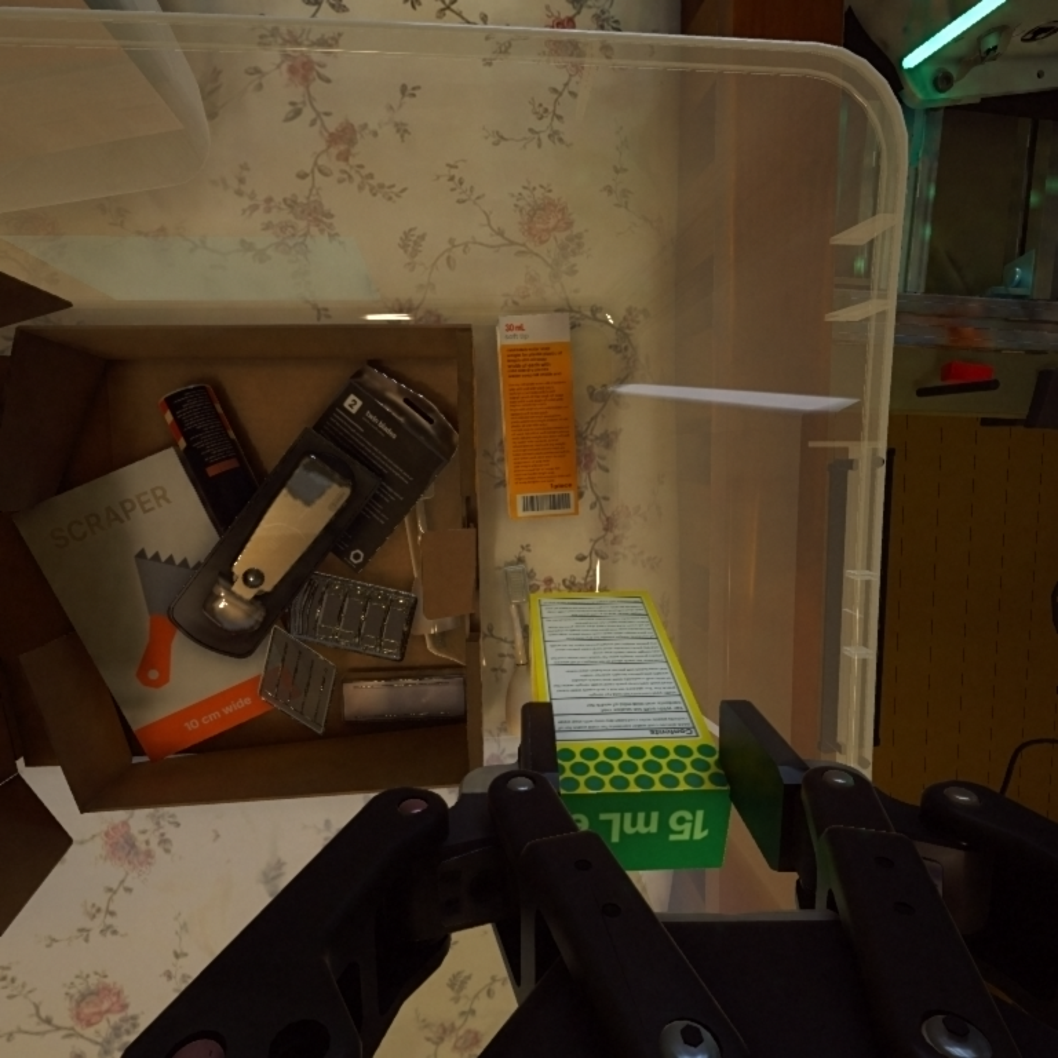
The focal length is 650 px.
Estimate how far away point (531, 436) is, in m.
0.44
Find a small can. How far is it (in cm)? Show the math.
Pixel: (201, 420)
Edges: (188, 464), (236, 440)
Size in pixels = sqrt((236 - 188)^2 + (464 - 440)^2) = 54 px
Real size ≈ 3.4 cm
Distance = focal length * real size / size in pixels = 650 * 3.4 / 54 = 40.9 cm
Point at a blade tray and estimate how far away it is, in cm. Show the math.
Pixel: (354, 602)
Edges: (342, 649), (358, 581)
Size in pixels = sqrt((358 - 342)^2 + (649 - 581)^2) = 70 px
Real size ≈ 4.9 cm
Distance = focal length * real size / size in pixels = 650 * 4.9 / 70 = 45.5 cm
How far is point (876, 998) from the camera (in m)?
0.07
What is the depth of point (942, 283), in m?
0.54
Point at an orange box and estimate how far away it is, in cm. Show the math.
Pixel: (533, 402)
Edges: (532, 315), (542, 517)
Size in pixels = sqrt((542 - 532)^2 + (517 - 315)^2) = 202 px
Real size ≈ 13.5 cm
Distance = focal length * real size / size in pixels = 650 * 13.5 / 202 = 43.4 cm
